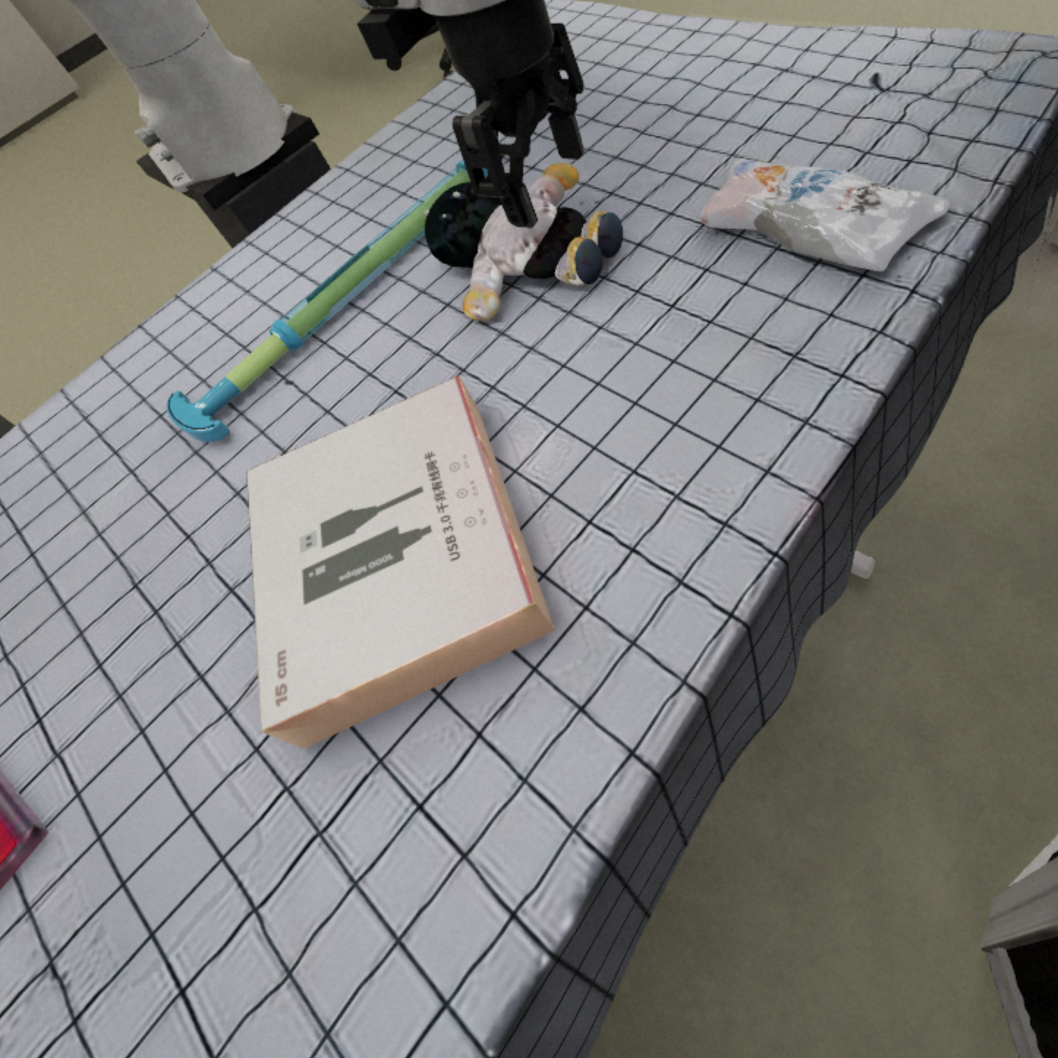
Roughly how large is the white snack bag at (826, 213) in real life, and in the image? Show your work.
Actual span: about 16.3 cm
Edges: (723, 185), (911, 236)
Apparent span = sqrt((911 - 723)^2 + (236 - 185)^2) = 195 px
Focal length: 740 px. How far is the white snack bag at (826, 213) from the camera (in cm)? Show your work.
Distance from the camera = focal length * actual span / apparent span = 740 * 16.3 / 195 = 61.9 cm
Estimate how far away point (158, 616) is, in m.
0.537
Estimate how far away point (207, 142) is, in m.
0.882
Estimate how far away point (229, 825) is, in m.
0.430
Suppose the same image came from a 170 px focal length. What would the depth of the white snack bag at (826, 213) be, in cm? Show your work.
Distance from the camera = focal length * actual span / apparent span = 170 * 16.3 / 195 = 14.2 cm
